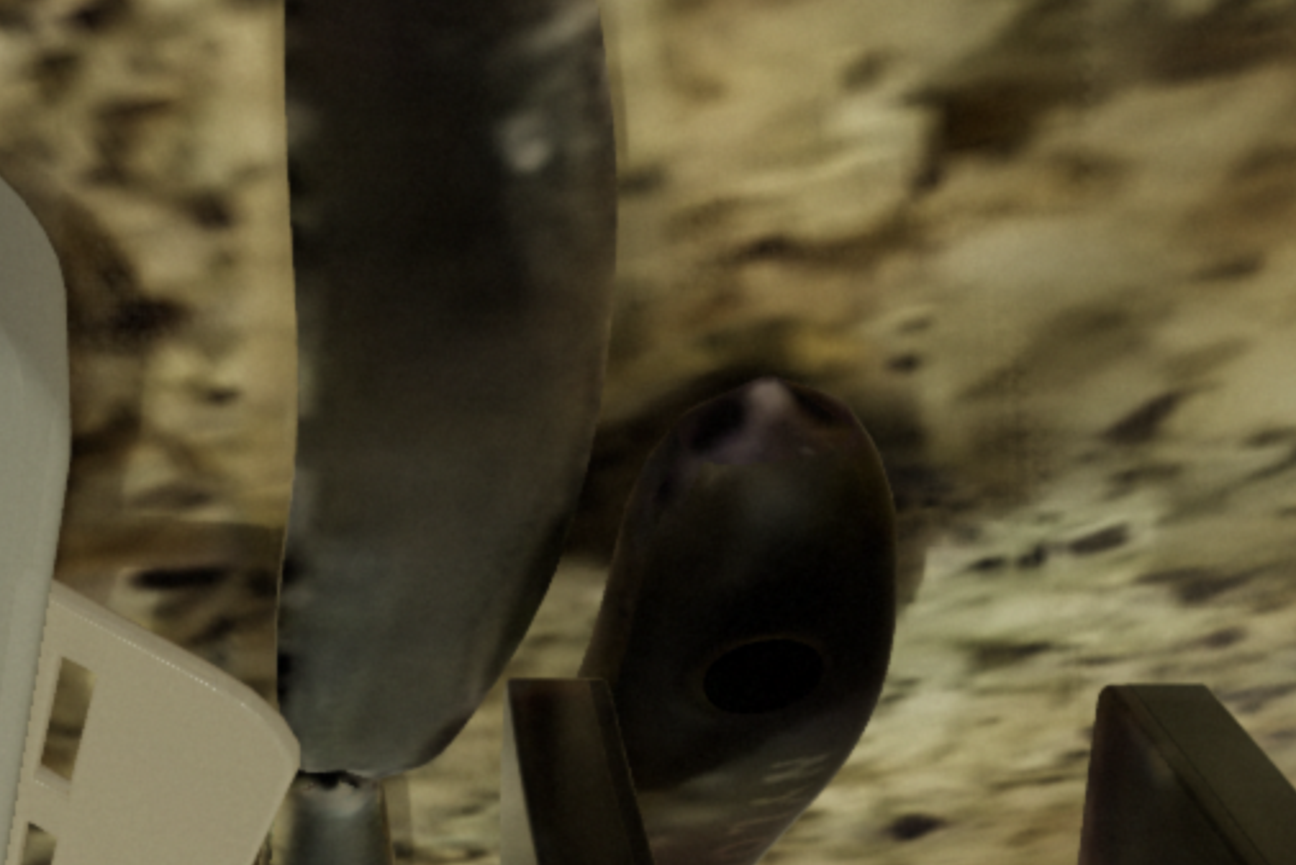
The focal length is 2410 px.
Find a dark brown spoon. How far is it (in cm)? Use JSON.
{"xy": [717, 594], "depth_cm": 16.3}
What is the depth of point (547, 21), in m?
0.122
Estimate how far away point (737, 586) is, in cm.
16.2
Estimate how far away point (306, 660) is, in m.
0.187
